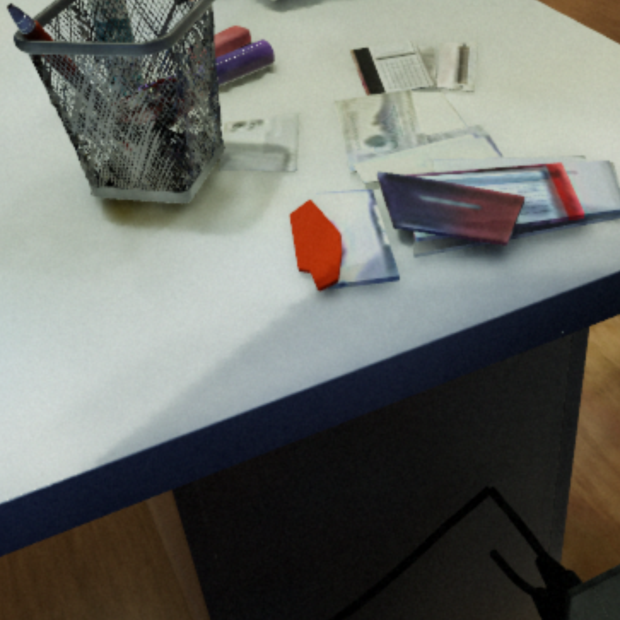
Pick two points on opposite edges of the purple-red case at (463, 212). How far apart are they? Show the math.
Real size ≈ 7.7 cm
Edges: (384, 199), (517, 221)
Size in pixels = sqrt((517 - 384)^2 + (221 - 199)^2) = 135 px
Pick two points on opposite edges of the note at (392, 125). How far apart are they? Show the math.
Real size ≈ 5.6 cm
Edges: (341, 137), (421, 119)
Size in pixels = sqrt((421 - 341)^2 + (137 - 119)^2) = 82 px
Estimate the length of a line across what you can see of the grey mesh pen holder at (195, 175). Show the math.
Real size ≈ 10.3 cm
Edges: (48, 94), (218, 87)
Size in pixels = sqrt((218 - 48)^2 + (94 - 87)^2) = 170 px
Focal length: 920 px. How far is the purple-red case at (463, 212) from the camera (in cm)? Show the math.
Distance = focal length * real size / size in pixels = 920 * 7.7 / 135 = 52.5 cm
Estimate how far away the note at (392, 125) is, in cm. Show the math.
Distance = focal length * real size / size in pixels = 920 * 5.6 / 82 = 62.8 cm
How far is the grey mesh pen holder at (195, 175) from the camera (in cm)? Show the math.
Distance = focal length * real size / size in pixels = 920 * 10.3 / 170 = 55.7 cm
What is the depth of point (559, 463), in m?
0.862
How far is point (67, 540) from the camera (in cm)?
130.1
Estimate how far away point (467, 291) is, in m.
0.484
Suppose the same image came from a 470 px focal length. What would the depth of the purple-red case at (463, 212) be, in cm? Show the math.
Distance = focal length * real size / size in pixels = 470 * 7.7 / 135 = 26.8 cm
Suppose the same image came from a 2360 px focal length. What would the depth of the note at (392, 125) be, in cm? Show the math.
Distance = focal length * real size / size in pixels = 2360 * 5.6 / 82 = 161.2 cm
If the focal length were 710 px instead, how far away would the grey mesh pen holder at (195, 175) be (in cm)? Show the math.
Distance = focal length * real size / size in pixels = 710 * 10.3 / 170 = 43.0 cm
